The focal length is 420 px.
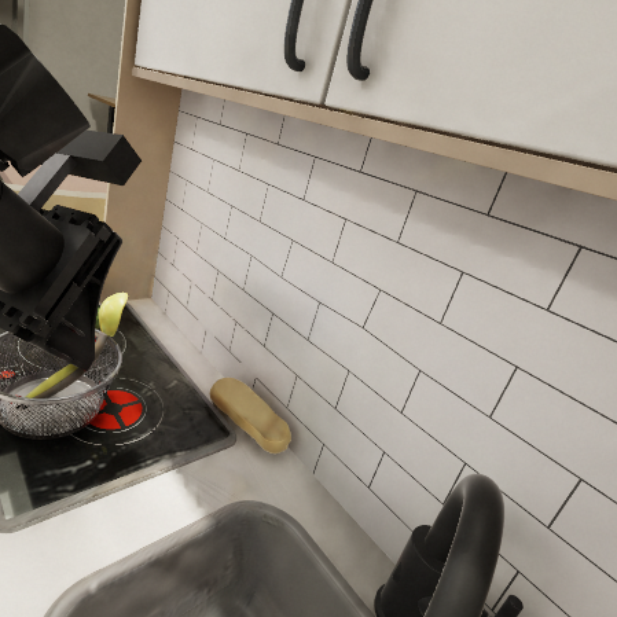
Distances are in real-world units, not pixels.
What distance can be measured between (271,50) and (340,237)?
14.3 cm

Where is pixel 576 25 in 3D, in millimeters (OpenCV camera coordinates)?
(101, -108, 165)

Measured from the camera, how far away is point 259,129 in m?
0.388

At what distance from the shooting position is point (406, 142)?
0.718ft

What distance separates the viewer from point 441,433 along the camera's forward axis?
0.298 meters

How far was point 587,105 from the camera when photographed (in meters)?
0.167

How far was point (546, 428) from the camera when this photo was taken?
254mm

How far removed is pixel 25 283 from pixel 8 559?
0.170m

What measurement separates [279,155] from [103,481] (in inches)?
11.89

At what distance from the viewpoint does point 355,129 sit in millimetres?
239

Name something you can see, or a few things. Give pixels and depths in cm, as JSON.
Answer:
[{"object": "silver wire mesh container", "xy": [81, 389], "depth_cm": 38.4}, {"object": "tan bread", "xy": [263, 426], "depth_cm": 39.2}, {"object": "yellow green spoon", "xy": [111, 303], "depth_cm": 36.3}]

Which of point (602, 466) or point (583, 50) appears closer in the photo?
point (583, 50)

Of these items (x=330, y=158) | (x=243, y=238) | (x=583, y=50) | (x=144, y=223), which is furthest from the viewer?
(x=144, y=223)

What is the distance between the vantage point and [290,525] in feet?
1.084

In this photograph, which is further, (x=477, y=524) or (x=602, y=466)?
(x=602, y=466)

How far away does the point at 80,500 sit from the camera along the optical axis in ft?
0.968

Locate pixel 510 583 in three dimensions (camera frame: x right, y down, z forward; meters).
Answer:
(0.117, 0.162, 0.280)

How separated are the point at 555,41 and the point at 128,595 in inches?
14.54
